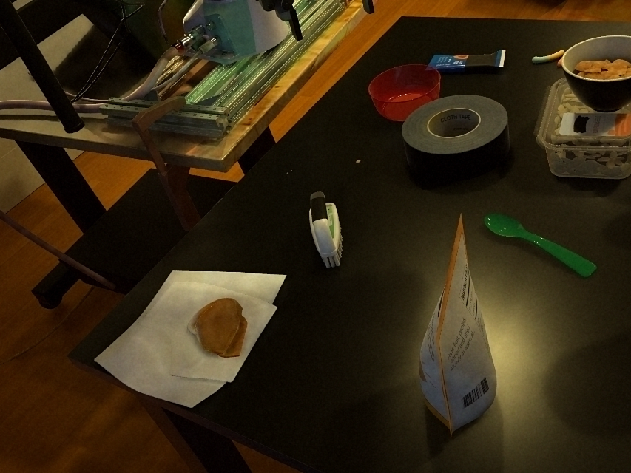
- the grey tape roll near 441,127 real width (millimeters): 148
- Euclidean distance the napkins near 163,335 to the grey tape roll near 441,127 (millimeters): 505
